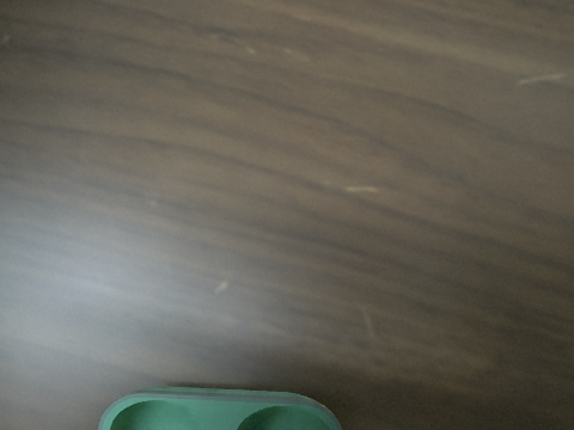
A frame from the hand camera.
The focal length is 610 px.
Measured from the camera, point column 383, row 106 is 17.4 centimetres away.
The estimated depth of point column 562, row 299 from the camera is 17.0 centimetres.
Point column 562, row 299 and point column 403, row 277 sit about 4.3 centimetres from each other.
From the viewpoint of this photo, point column 403, row 277 is 16.8 centimetres away.
Along the camera's viewing axis, point column 362, row 43 is 17.5 centimetres out.
From where the picture was taken, point column 274, row 184 is about 16.9 centimetres away.
